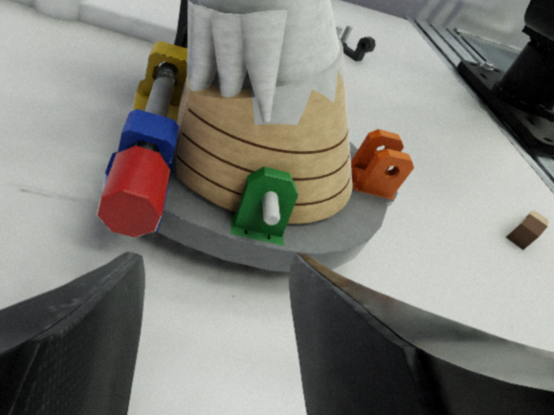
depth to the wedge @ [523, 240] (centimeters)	34.5
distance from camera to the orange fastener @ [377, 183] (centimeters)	25.4
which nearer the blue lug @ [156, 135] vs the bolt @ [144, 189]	bolt
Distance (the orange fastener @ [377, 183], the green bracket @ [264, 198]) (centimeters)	8.8
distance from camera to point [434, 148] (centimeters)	42.4
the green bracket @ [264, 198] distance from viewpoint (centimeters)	19.2
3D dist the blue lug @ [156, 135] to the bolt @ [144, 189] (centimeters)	3.6
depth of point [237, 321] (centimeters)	20.8
